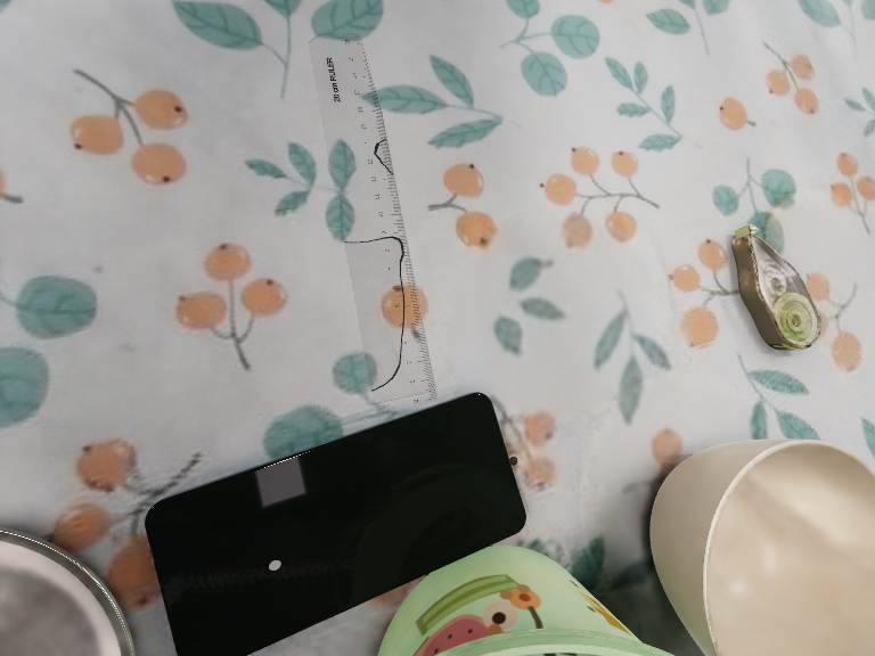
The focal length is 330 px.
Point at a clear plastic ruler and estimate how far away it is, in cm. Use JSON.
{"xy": [343, 105], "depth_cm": 18.0}
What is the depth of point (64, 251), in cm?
15.0
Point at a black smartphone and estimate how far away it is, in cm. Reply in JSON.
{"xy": [458, 498], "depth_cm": 16.4}
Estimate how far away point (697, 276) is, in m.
0.215
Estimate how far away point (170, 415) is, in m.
0.152
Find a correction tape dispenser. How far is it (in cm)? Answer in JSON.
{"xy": [761, 287], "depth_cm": 20.8}
